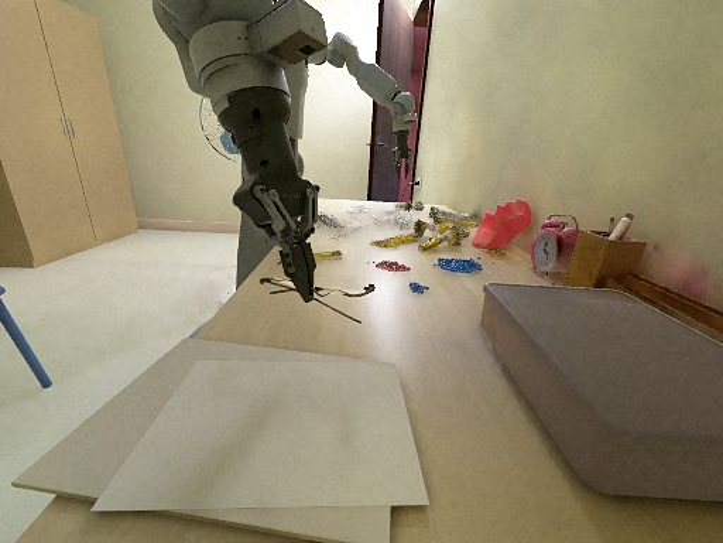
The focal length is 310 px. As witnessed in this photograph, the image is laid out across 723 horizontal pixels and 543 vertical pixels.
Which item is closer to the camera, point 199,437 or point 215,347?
point 199,437

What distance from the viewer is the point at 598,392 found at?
21.4 cm

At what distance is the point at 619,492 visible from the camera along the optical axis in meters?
0.20

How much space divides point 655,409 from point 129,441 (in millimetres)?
357

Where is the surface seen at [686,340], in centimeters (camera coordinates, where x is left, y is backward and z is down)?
(-30.5, -28.8, 6.4)

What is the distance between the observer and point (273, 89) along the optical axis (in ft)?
0.90

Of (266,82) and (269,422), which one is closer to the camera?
(269,422)

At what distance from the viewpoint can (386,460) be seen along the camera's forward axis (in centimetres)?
21.2

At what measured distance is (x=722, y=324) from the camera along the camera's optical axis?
328mm

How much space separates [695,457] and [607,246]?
33.5cm

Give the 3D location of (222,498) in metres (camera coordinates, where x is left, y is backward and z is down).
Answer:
(0.083, -0.183, 0.135)

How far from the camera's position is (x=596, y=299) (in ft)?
1.21

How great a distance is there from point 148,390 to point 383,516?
213 mm

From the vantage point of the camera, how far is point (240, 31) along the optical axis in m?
0.26

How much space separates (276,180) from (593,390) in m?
0.31

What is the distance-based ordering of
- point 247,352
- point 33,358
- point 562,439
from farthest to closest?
point 33,358 > point 247,352 > point 562,439

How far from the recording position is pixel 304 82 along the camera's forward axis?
87.9 cm
